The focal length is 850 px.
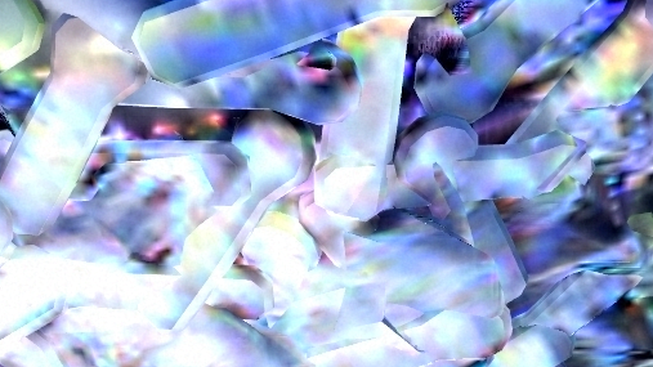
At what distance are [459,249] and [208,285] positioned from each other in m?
0.038

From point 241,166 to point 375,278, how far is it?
0.079ft

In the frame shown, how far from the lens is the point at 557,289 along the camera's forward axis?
5.26 inches

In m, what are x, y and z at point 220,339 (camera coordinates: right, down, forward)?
(-0.016, 0.023, 0.130)

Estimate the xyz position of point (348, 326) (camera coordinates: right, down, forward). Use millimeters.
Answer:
(3, 21, 128)

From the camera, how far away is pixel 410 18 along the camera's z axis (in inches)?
4.09

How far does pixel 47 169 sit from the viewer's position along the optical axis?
12.3cm

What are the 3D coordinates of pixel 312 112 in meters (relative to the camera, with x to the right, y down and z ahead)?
(-0.002, -0.009, 0.111)

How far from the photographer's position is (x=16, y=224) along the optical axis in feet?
0.425

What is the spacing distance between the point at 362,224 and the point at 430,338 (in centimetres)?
2.1

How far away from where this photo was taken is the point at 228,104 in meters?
0.114

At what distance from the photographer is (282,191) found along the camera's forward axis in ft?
0.389

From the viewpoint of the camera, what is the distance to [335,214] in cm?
11.8

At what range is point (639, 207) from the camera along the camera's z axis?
0.125 meters

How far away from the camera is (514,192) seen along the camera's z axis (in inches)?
4.72

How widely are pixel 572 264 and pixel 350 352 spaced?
0.037 metres
